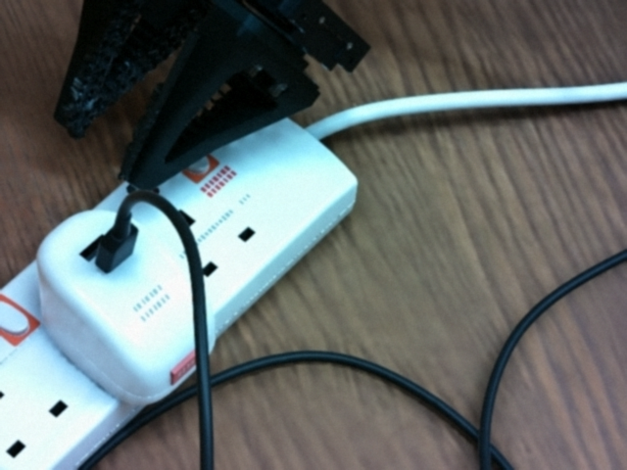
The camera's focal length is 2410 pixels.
### Work out how far the black charging cable at (x=202, y=377) is from the camera's viewpoint.
750 millimeters

### Estimate depth: the point at (x=479, y=241).
991 millimeters

### distance camera the point at (x=361, y=273)
975 millimeters

### what depth is the point at (x=543, y=412) at
950 millimeters

